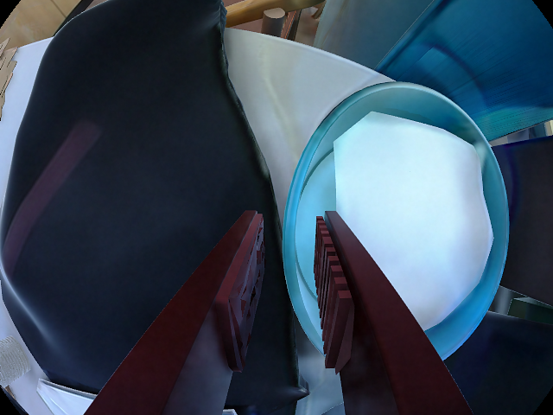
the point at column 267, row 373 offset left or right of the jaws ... left: 10 millimeters
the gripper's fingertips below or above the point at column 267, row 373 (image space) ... above
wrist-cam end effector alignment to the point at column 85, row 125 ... left: 121 millimeters and up: 52 millimeters
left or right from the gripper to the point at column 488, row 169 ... right
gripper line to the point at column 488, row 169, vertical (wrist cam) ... up: 28 millimeters
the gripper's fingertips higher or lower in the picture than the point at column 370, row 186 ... lower
